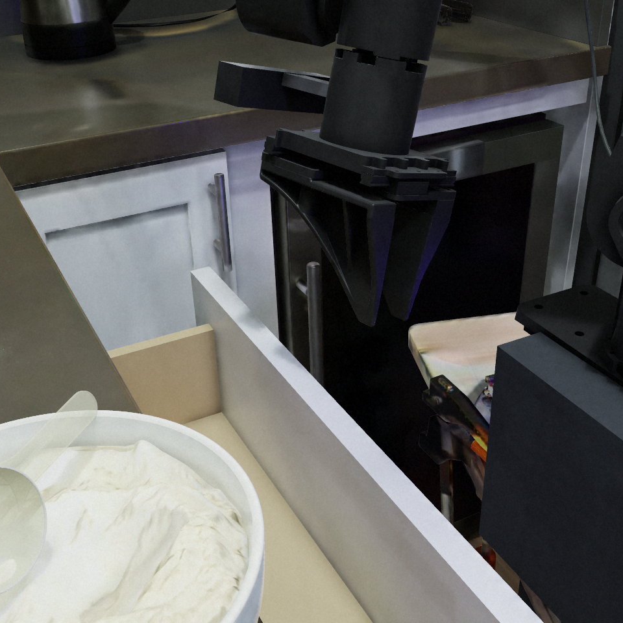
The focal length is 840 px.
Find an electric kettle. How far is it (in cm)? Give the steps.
Pixel: (45, 41)
Opposite edges: (24, 40), (115, 37)
Apparent span = √((115 − 24)² + (40 − 37)²) = 91 px
Actual span ≈ 13.6 cm
Distance from the camera = focal length × actual span / apparent span = 840 × 13.6 / 91 = 125.5 cm
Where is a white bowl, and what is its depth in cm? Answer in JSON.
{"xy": [128, 426], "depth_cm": 37.1}
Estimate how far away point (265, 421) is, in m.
0.66
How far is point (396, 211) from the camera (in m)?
0.53
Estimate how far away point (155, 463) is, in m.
0.37
